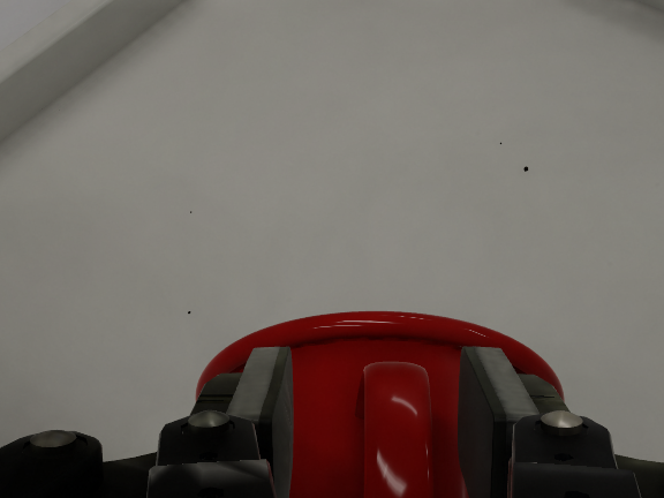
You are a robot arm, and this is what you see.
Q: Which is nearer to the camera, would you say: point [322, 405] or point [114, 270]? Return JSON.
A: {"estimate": "point [322, 405]"}
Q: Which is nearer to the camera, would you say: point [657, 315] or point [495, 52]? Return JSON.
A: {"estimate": "point [657, 315]"}
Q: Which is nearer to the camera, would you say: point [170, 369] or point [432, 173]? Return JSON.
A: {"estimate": "point [170, 369]"}
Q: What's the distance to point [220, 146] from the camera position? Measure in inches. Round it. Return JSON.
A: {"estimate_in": 15}
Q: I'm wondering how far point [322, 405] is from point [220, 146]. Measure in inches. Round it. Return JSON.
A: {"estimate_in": 8}
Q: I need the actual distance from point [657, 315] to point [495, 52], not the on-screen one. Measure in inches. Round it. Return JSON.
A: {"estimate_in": 6}
